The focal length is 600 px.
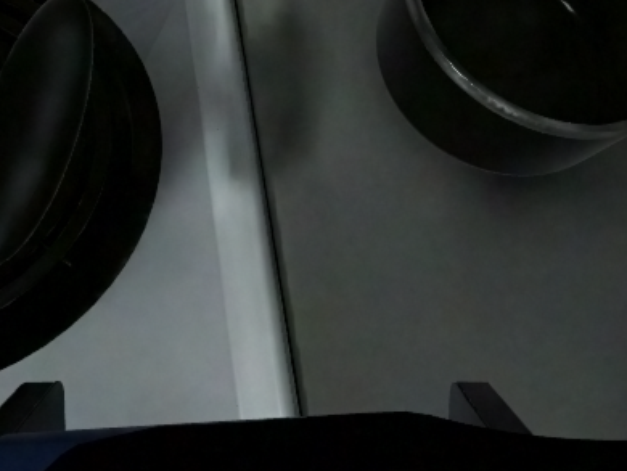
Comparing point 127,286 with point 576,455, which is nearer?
point 576,455

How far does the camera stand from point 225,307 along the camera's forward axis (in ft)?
0.974

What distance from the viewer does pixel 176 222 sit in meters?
0.302

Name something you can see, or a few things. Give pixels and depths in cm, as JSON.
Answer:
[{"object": "black pan", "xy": [426, 111], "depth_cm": 29.3}]

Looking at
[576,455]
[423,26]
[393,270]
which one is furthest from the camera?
[393,270]

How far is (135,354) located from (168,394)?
2.4 cm

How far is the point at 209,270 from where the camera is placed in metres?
0.300

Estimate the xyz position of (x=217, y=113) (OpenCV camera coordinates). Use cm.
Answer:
(-5.2, -6.6, 31.2)

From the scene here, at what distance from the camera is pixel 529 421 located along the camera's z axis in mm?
306

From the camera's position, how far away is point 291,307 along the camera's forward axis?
0.978 ft

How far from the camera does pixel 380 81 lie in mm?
336

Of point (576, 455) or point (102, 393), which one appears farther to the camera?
point (102, 393)

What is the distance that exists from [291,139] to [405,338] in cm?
11.8

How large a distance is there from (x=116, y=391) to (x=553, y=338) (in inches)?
8.57

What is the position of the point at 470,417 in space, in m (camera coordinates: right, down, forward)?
(0.024, 0.028, 0.100)

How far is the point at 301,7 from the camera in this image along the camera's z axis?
1.112ft

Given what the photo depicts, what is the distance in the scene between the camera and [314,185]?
1.033 feet

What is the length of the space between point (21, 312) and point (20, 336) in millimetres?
19
